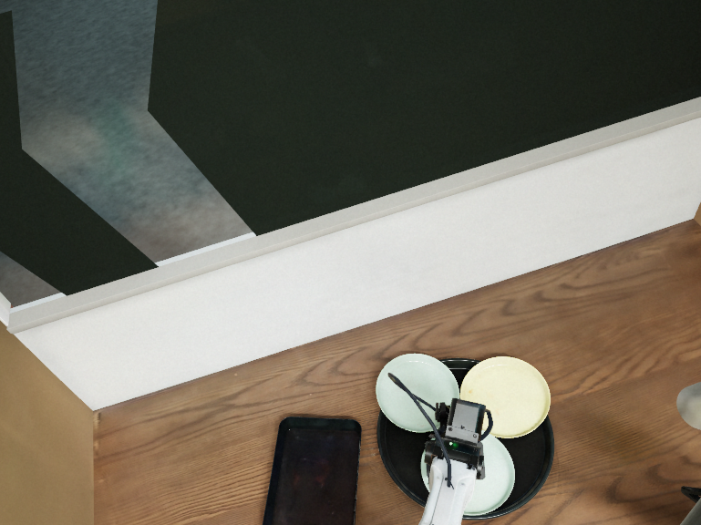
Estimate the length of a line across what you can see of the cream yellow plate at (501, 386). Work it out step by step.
Real size ≈ 17.9 cm
Edges: (480, 362), (536, 428)
Apparent size = √((536 - 480)² + (428 - 362)²) = 87 px
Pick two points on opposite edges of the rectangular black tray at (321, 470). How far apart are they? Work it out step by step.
Real size ≈ 18.3 cm
Edges: (270, 478), (357, 485)
Apparent size = √((357 - 270)² + (485 - 478)²) = 87 px
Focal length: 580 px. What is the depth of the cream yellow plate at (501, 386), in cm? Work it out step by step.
Distance from the camera = focal length × real size / apparent size = 580 × 17.9 / 87 = 119.3 cm
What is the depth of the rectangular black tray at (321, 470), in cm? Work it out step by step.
Distance from the camera = focal length × real size / apparent size = 580 × 18.3 / 87 = 122.0 cm
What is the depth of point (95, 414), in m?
1.451
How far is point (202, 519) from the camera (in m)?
1.233
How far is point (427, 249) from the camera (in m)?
1.321
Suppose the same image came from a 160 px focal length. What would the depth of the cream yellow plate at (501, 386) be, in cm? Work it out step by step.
Distance from the camera = focal length × real size / apparent size = 160 × 17.9 / 87 = 32.9 cm
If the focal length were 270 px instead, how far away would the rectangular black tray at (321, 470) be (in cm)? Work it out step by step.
Distance from the camera = focal length × real size / apparent size = 270 × 18.3 / 87 = 56.8 cm
